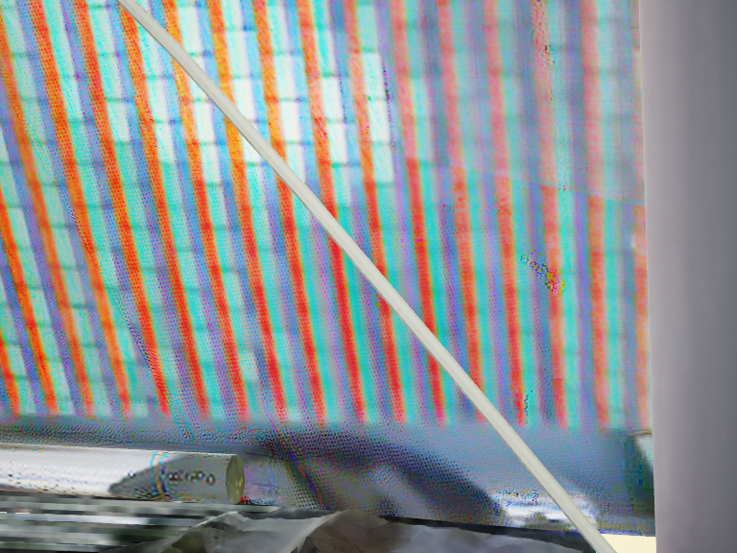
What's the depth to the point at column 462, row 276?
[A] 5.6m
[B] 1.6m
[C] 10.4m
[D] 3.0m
B

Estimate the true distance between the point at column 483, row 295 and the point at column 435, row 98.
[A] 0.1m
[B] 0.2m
B

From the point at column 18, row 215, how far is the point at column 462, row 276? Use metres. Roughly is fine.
0.4m

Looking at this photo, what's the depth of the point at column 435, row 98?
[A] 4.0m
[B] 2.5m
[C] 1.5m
C

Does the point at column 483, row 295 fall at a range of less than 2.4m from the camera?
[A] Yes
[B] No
A

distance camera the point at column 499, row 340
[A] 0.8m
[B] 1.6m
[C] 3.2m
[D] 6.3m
B

